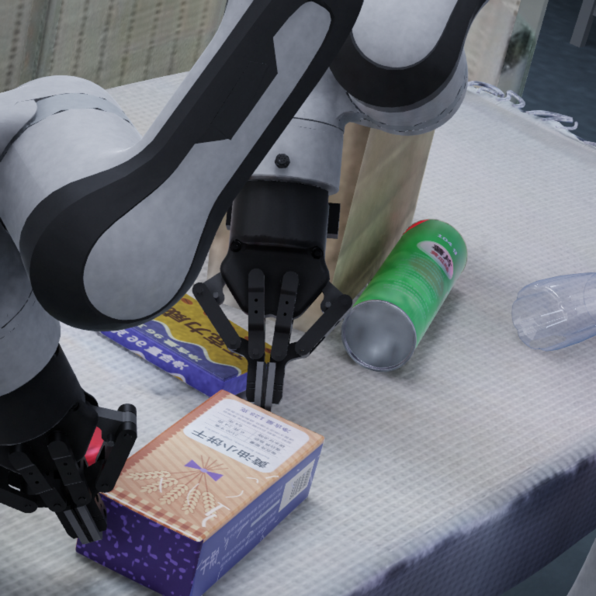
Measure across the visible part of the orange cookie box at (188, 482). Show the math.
Actual size ≈ 10.6 cm
Edges: (150, 441), (252, 549)
Apparent size = √((252 - 150)² + (549 - 441)²) = 149 px
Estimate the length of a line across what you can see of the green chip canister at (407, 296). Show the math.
Actual size ≈ 6.3 cm
Edges: (375, 274), (435, 316)
Apparent size = √((435 - 375)² + (316 - 274)²) = 73 px
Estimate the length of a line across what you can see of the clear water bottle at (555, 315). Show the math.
Actual size ≈ 6.7 cm
Edges: (551, 277), (559, 349)
Apparent size = √((559 - 551)² + (349 - 277)²) = 72 px
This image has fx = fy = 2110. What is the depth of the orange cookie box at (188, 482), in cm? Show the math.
Distance = focal length · actual size / apparent size = 2110 · 10.6 / 149 = 150.1 cm
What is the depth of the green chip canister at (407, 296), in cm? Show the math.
Distance = focal length · actual size / apparent size = 2110 · 6.3 / 73 = 182.1 cm
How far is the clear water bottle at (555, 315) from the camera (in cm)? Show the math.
Distance = focal length · actual size / apparent size = 2110 · 6.7 / 72 = 196.3 cm
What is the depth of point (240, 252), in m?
1.62
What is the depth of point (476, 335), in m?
1.91
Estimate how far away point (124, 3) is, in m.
2.57
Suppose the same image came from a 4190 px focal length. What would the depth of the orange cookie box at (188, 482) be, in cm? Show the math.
Distance = focal length · actual size / apparent size = 4190 · 10.6 / 149 = 298.1 cm
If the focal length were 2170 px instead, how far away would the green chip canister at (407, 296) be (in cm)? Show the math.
Distance = focal length · actual size / apparent size = 2170 · 6.3 / 73 = 187.3 cm
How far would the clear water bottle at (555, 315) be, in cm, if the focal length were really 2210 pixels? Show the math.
Distance = focal length · actual size / apparent size = 2210 · 6.7 / 72 = 205.7 cm
